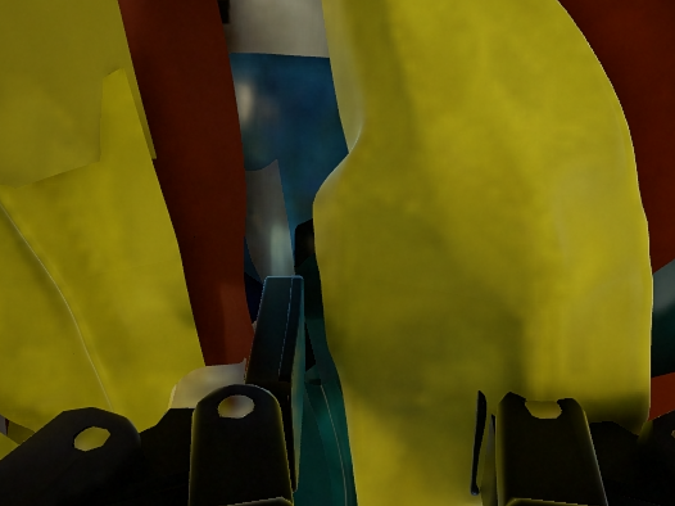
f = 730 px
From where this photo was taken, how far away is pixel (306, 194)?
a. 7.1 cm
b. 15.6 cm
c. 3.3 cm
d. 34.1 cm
b
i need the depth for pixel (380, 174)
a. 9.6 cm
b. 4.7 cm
a
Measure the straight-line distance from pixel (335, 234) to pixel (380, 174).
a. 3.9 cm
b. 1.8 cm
b
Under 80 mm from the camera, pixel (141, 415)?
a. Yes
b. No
b
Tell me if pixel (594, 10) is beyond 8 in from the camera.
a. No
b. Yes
a
